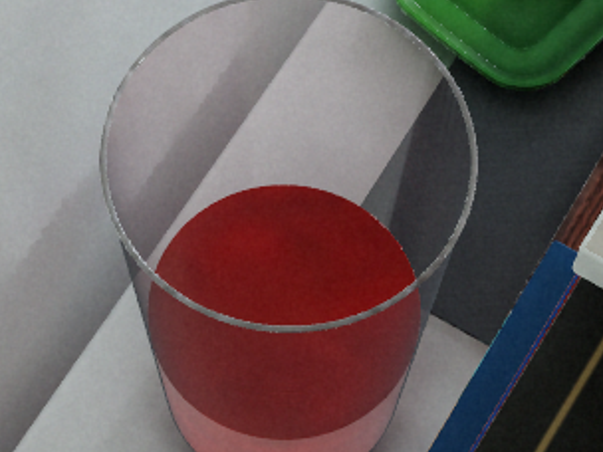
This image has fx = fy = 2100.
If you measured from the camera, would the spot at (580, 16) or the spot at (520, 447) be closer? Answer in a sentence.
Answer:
The spot at (520, 447) is closest.
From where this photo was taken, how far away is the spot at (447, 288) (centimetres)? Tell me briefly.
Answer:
Roughly 67.5 cm.
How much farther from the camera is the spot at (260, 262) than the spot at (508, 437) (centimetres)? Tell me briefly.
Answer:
24.3 cm behind.
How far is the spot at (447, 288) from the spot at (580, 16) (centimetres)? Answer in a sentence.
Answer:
They're about 10.6 cm apart.
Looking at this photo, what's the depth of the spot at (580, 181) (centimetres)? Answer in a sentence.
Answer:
I'd say 69.1 cm.
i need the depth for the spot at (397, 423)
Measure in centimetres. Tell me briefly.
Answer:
Maybe 65.9 cm.
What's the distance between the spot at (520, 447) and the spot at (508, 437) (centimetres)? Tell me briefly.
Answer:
Roughly 0.3 cm in a straight line.
